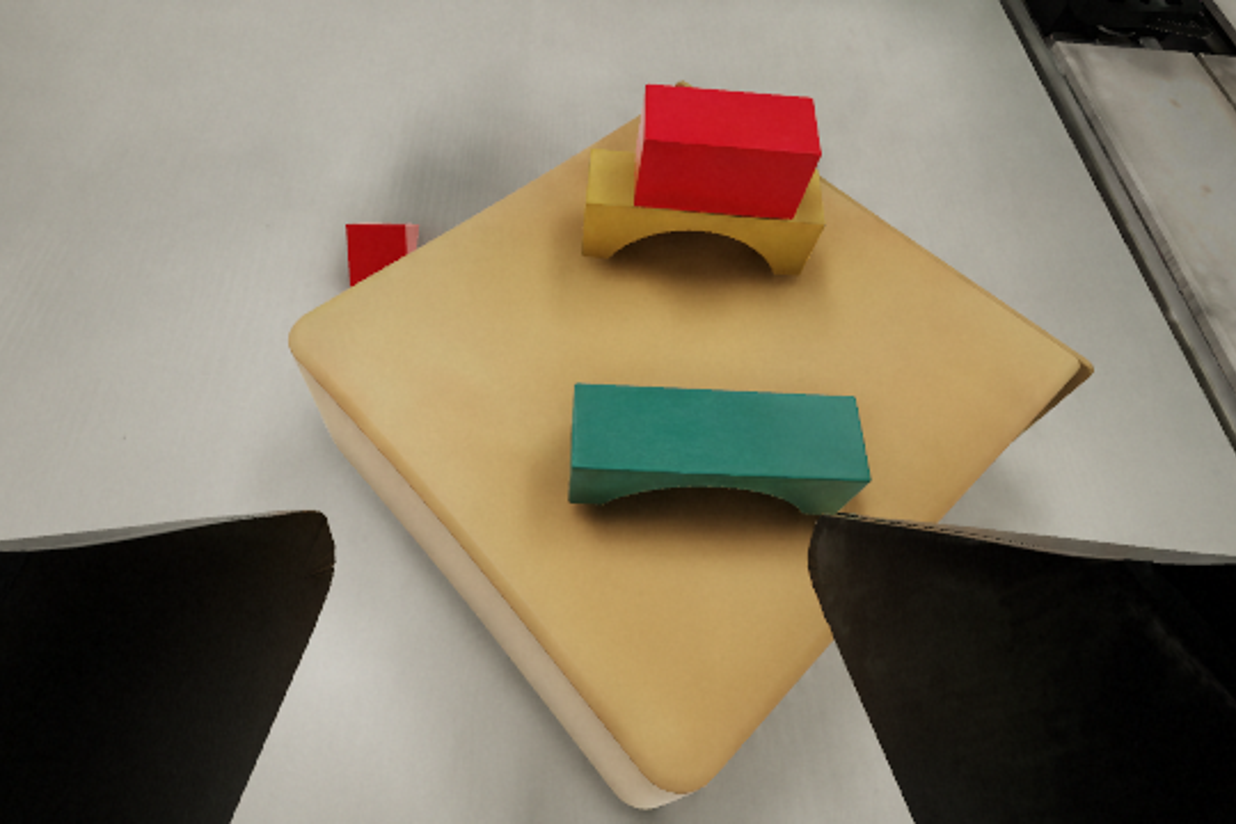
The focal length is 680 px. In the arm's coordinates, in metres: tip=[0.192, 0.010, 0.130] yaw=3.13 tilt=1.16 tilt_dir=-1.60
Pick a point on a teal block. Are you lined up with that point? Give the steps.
Teal block: at (751, 452)
Where the gripper would land, going straight down: (563, 601)
Offset right in the picture ≈ 0.047 m
Offset up in the picture ≈ 0.032 m
Picture right, in the arm's axes = (cos(yaw), sin(yaw)) = (cos(3.13), sin(3.13)) = (-1.000, 0.012)
Picture up, in the arm's axes = (-sin(yaw), cos(yaw)) = (-0.012, -1.000)
Move = offset right × picture right + offset up × picture up = 0.047 × (-1.000, 0.012) + 0.032 × (-0.012, -1.000) = (-0.047, -0.031) m
Target = tip + move = (0.192, 0.010) + (-0.047, -0.031) = (0.145, -0.021) m
Length of the move = √((-0.047)² + (-0.031)²) = 0.056 m
Lined up (within 0.02 m)? 0.056 ≥ 0.02, so no
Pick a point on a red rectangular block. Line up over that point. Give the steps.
Red rectangular block: at (694, 129)
Where the gripper would land, going straight down: (563, 601)
Offset right in the picture ≈ 0.034 m
Offset up in the picture ≈ 0.120 m
Picture right, in the arm's axes = (cos(yaw), sin(yaw)) = (cos(3.13), sin(3.13)) = (-1.000, 0.012)
Picture up, in the arm's axes = (-sin(yaw), cos(yaw)) = (-0.012, -1.000)
Move = offset right × picture right + offset up × picture up = 0.034 × (-1.000, 0.012) + 0.120 × (-0.012, -1.000) = (-0.035, -0.120) m
Target = tip + move = (0.192, 0.010) + (-0.035, -0.120) = (0.157, -0.110) m
Length of the move = √((-0.035)² + (-0.120)²) = 0.125 m
Already lined up (within 0.02 m)? 0.125 ≥ 0.02, so no
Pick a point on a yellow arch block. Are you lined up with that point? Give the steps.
Yellow arch block: at (605, 193)
Where the gripper would land, going straight down: (563, 601)
Offset right in the picture ≈ 0.011 m
Offset up in the picture ≈ 0.121 m
Picture right, in the arm's axes = (cos(yaw), sin(yaw)) = (cos(3.13), sin(3.13)) = (-1.000, 0.012)
Picture up, in the arm's axes = (-sin(yaw), cos(yaw)) = (-0.012, -1.000)
Move = offset right × picture right + offset up × picture up = 0.011 × (-1.000, 0.012) + 0.121 × (-0.012, -1.000) = (-0.012, -0.121) m
Target = tip + move = (0.192, 0.010) + (-0.012, -0.121) = (0.180, -0.111) m
Length of the move = √((-0.012)² + (-0.121)²) = 0.122 m
Lined up (within 0.02 m)? 0.122 ≥ 0.02, so no
